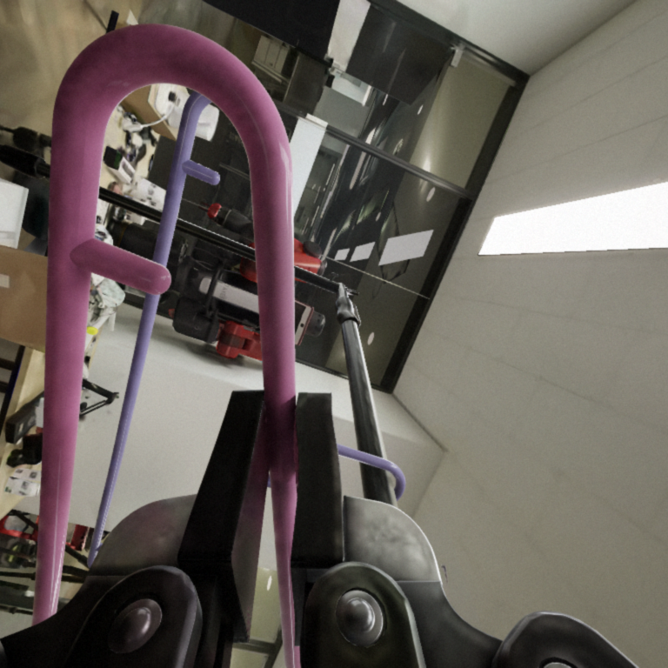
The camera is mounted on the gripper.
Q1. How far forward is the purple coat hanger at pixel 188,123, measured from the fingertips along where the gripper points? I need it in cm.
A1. 11.0 centimeters

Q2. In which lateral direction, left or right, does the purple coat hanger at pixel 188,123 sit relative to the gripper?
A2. left

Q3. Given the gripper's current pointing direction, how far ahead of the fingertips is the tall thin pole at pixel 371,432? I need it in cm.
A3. 15.7 centimeters

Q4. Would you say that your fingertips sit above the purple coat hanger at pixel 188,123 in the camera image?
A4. no

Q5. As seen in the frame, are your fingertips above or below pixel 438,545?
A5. above

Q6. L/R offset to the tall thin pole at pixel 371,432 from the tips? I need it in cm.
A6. right: 5.7 centimeters

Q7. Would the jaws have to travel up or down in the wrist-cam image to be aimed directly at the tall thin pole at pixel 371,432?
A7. down

